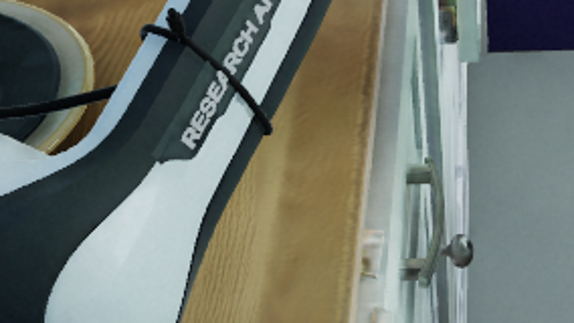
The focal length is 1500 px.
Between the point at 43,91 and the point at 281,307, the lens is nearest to the point at 281,307.
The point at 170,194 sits five hundred sixty-nine millimetres from the camera.
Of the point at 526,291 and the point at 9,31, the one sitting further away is the point at 526,291.
